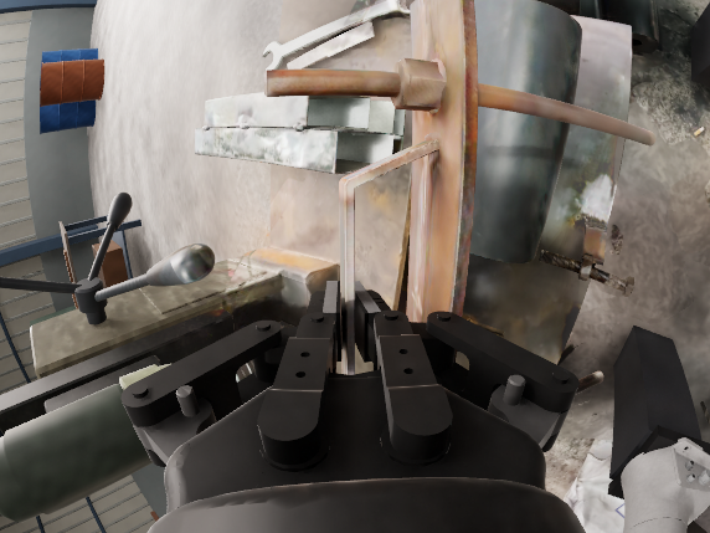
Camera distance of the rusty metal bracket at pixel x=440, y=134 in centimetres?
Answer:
About 12.0 cm.
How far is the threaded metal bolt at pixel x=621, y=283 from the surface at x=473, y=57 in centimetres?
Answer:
About 37.8 cm.
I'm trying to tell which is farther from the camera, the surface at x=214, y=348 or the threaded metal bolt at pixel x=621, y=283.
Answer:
The threaded metal bolt at pixel x=621, y=283.
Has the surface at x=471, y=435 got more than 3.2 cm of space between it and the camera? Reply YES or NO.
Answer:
YES.
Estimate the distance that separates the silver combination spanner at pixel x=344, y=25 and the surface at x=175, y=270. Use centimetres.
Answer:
About 34.3 cm.
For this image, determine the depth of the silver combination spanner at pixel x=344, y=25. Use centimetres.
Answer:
About 34.0 cm.
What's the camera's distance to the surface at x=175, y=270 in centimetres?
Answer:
About 22.8 cm.
